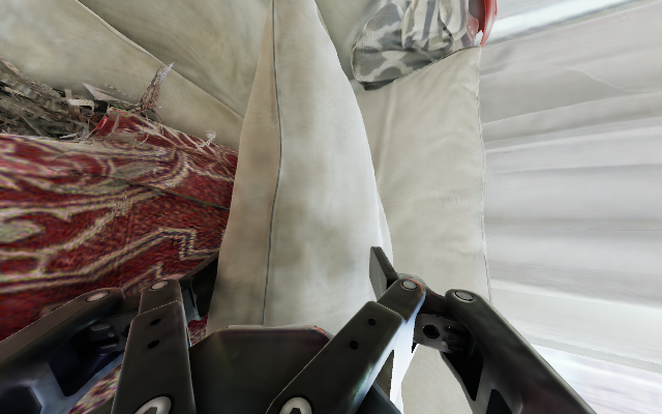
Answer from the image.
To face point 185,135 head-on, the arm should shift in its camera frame up.
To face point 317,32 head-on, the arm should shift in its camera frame up.
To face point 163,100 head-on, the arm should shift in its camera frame up.
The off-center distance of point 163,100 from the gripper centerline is 0.093 metres left.
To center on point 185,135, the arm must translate left.
